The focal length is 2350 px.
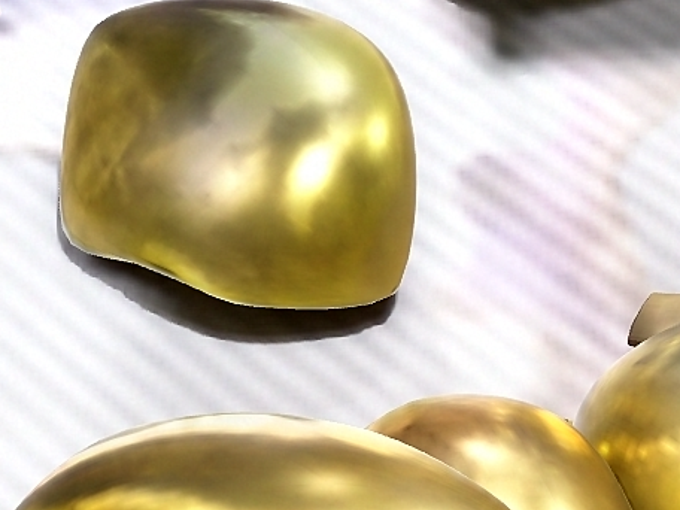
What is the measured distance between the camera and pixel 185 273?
18.19 inches

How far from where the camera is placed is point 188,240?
460mm

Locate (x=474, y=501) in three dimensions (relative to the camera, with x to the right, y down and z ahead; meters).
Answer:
(0.018, 0.033, 0.318)

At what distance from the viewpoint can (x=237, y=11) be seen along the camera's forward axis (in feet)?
1.593

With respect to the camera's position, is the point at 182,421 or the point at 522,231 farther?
the point at 522,231

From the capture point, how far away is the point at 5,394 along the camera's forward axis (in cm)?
46.7

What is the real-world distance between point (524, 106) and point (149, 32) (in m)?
0.082

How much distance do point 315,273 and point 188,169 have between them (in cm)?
3.3

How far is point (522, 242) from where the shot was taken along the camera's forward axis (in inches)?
19.06

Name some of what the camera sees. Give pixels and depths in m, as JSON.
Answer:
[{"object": "gold ornament", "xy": [219, 146], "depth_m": 0.464}]

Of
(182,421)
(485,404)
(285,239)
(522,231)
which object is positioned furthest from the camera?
(522,231)

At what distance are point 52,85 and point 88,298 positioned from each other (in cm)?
5.9

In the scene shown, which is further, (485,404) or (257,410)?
(257,410)

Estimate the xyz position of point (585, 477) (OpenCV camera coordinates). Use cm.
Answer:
(3.6, 3.3, 34.9)

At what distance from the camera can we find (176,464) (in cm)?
31.8

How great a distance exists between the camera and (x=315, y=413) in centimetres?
46.1

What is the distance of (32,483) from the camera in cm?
45.4

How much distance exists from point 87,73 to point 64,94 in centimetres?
2.4
